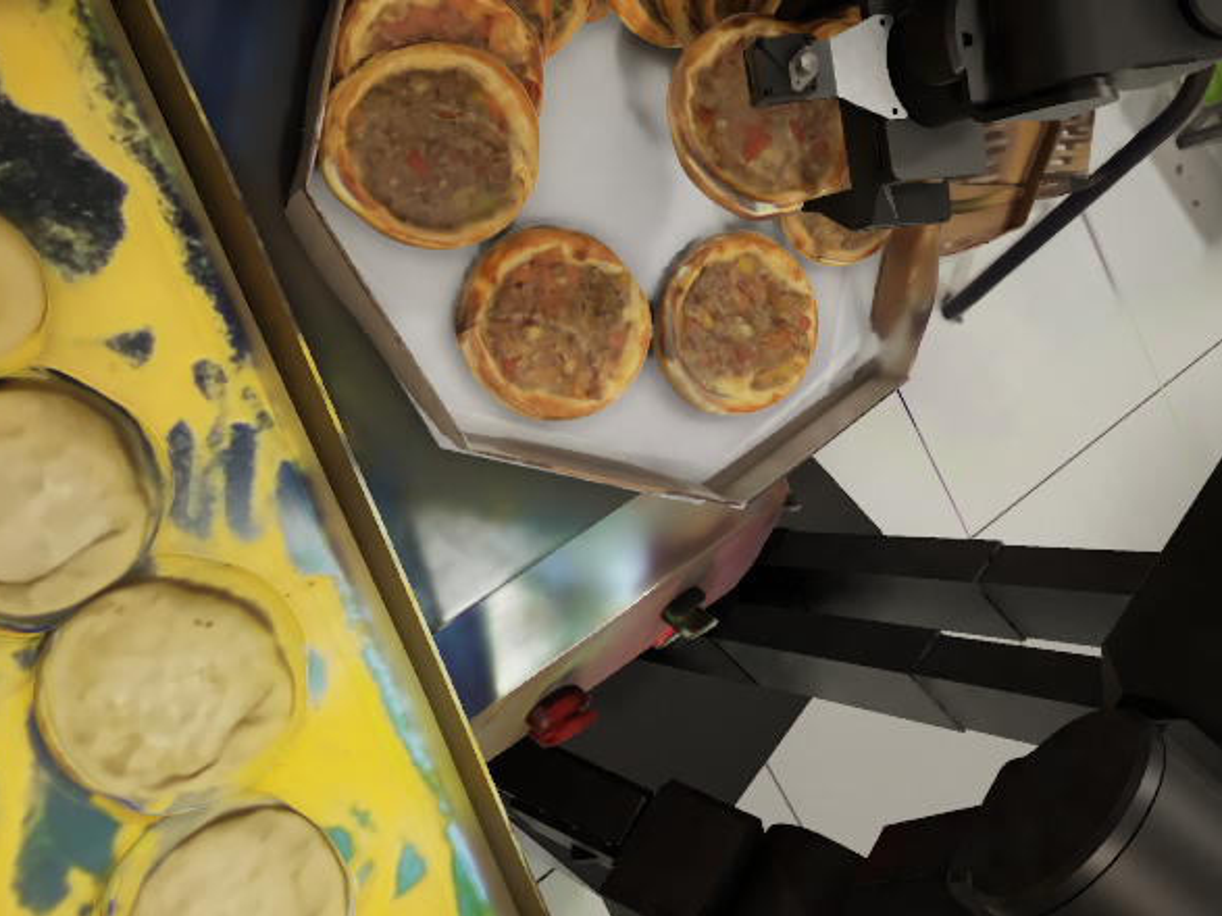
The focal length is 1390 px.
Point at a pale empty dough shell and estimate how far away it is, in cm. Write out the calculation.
Pixel: (94, 504)
Edges: (57, 370), (57, 626)
Size in pixels = 626 - 370 = 256 px
Physical size ≈ 11.5 cm
Depth = focal length * physical size / size in pixels = 1390 * 11.5 / 256 = 62.4 cm
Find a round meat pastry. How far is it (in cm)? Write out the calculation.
Pixel: (565, 298)
Edges: (483, 255), (622, 394)
Size in pixels = sqrt((622 - 483)^2 + (394 - 255)^2) = 197 px
Physical size ≈ 10.4 cm
Depth = focal length * physical size / size in pixels = 1390 * 10.4 / 197 = 73.4 cm
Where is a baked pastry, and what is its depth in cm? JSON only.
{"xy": [646, 21], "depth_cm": 74.9}
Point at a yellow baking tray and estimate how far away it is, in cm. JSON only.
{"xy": [169, 313], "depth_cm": 65.3}
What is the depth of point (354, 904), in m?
0.691
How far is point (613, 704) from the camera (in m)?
1.697
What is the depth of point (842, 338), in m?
0.840
